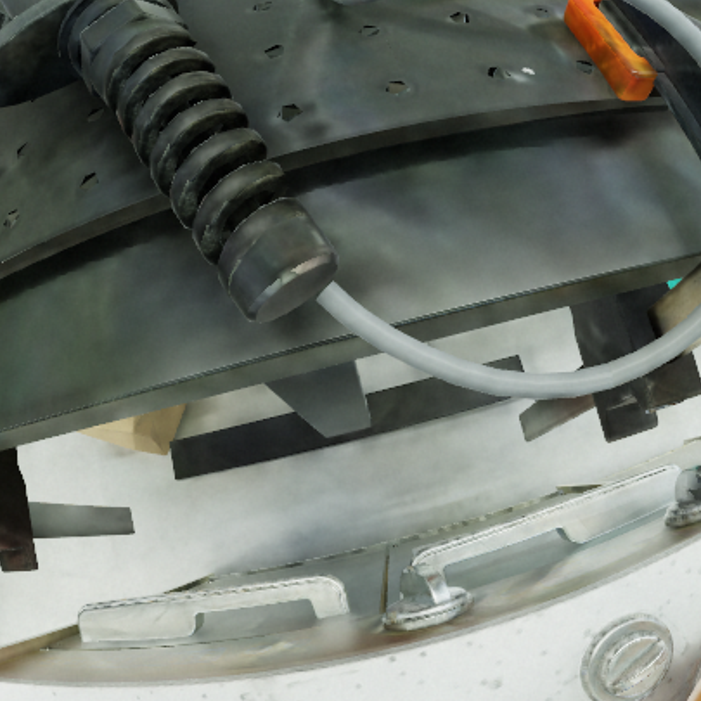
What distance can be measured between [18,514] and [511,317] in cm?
20.9

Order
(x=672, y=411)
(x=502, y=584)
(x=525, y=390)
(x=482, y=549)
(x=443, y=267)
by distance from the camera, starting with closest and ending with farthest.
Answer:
1. (x=525, y=390)
2. (x=443, y=267)
3. (x=502, y=584)
4. (x=482, y=549)
5. (x=672, y=411)

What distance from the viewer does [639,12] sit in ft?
0.276

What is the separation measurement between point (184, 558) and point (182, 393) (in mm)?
780

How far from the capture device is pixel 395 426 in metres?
0.729

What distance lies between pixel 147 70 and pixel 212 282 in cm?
4.7

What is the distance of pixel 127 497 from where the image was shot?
0.791 metres

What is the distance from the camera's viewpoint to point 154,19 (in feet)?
0.255

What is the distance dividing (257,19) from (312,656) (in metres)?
0.282

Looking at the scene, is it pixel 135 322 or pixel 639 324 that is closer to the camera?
pixel 135 322

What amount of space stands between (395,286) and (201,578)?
2.436 ft

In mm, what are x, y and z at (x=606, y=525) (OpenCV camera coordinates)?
(197, 134, 320)

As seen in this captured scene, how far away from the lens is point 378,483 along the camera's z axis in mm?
767

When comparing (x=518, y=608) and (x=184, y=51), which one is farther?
(x=518, y=608)

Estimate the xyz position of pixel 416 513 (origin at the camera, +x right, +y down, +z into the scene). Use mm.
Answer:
(106, 263, 748)

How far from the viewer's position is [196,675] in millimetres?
217

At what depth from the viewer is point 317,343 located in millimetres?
95

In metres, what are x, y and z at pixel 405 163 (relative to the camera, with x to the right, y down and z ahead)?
(0.013, -0.043, 0.106)

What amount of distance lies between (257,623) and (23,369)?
1.046 feet

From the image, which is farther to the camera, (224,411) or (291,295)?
(224,411)

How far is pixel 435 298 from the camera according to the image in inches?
3.77

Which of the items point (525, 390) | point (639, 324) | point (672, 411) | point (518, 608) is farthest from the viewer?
point (672, 411)

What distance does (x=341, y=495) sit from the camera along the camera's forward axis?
766mm
